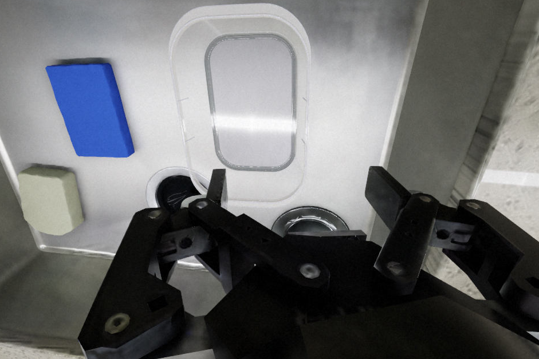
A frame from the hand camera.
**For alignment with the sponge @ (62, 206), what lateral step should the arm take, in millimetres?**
It's 299 mm to the left.

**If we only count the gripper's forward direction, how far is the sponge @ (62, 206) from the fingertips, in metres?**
The sponge @ (62, 206): 0.192 m.

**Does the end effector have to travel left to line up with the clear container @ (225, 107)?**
yes

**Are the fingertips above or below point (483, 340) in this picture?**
In the picture, the fingertips are above point (483, 340).

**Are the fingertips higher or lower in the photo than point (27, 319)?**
The fingertips are higher in the photo.

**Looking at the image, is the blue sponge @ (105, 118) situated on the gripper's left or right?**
Left, as far as I can tell.

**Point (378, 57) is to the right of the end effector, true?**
yes

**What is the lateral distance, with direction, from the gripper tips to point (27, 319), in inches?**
Probably 12.6 in to the left.

